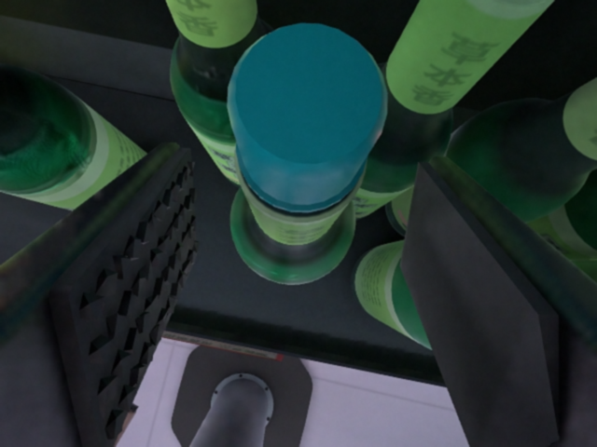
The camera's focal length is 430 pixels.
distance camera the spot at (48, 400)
It's roughly 4.2 cm from the lens.
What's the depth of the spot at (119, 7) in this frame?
Approximately 19.4 cm.
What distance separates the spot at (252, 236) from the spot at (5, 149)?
My estimate is 8.6 cm.
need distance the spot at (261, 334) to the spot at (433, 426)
roughly 146.5 cm
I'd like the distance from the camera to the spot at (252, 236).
It's about 13.9 cm away.
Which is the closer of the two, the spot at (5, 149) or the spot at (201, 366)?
It looks like the spot at (5, 149) is nearer.
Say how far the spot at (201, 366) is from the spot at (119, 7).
About 143.5 cm.
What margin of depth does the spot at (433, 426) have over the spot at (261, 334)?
The gap is 122.3 cm.
